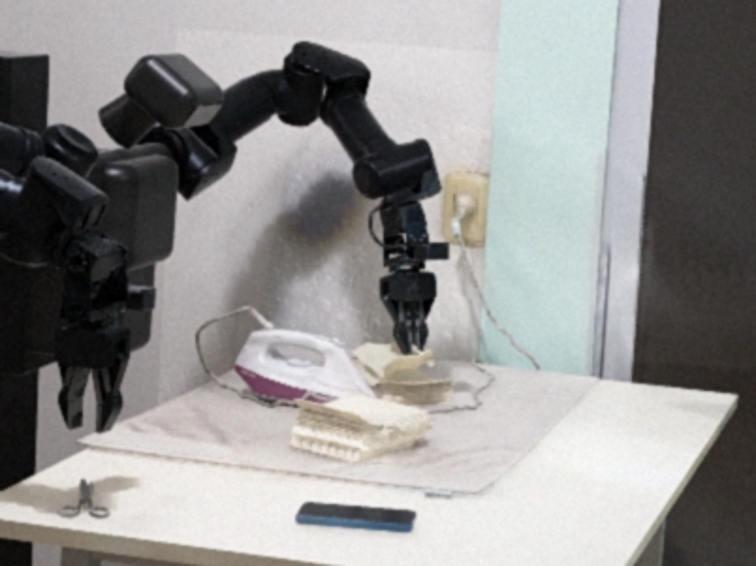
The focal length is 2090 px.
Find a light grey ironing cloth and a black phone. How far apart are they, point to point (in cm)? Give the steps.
Light grey ironing cloth: at (230, 439), depth ~ 304.0 cm
Black phone: at (307, 512), depth ~ 266.6 cm
Gap across the image ~ 15.4 cm
Depth gap = 304.0 - 266.6 = 37.4 cm
Distance = sqrt(gap across the image**2 + depth gap**2) = sqrt(15.4**2 + 37.4**2) = 40.4 cm
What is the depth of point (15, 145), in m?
2.878
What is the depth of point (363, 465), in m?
2.950
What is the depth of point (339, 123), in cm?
354.2
